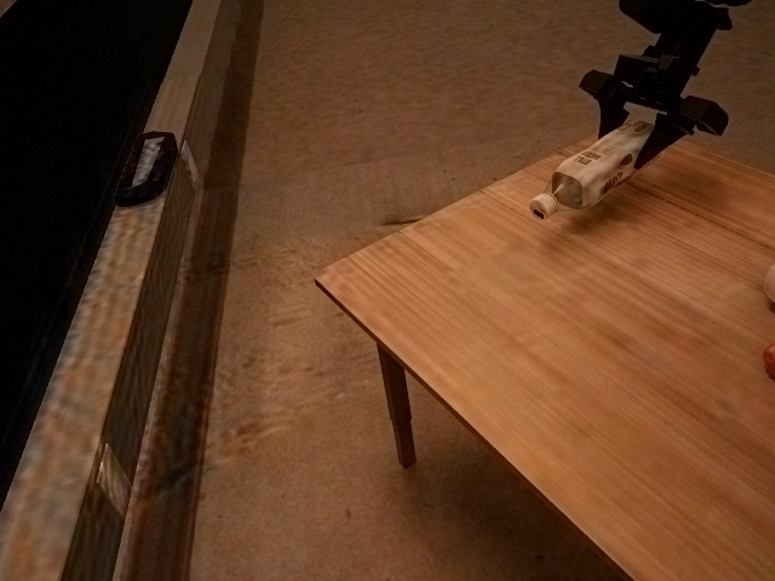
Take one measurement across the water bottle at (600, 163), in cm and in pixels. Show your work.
Physical span ≈ 6.4 cm
Endpoints: (589, 146), (617, 187)
Span in the image = √((617 − 589)² + (187 − 146)²) = 50 px
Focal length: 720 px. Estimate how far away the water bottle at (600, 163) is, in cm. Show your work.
Depth = focal length × physical span ÷ span in the image = 720 × 6.4 ÷ 50 = 92.2 cm
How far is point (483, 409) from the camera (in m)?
0.764
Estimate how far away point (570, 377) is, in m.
0.777
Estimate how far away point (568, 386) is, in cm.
76.7
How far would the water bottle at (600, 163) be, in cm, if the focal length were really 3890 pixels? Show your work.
Depth = focal length × physical span ÷ span in the image = 3890 × 6.4 ÷ 50 = 497.9 cm
